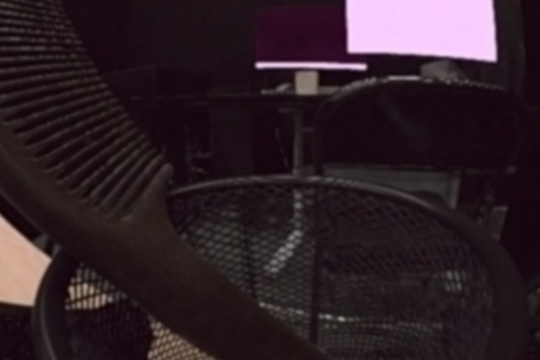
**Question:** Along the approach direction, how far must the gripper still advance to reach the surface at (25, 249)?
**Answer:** 9.1 centimeters

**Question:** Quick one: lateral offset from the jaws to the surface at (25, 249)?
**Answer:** left 25.9 centimeters

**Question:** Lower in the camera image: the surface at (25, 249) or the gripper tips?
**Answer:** the gripper tips

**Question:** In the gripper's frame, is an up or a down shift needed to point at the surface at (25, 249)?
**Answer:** down

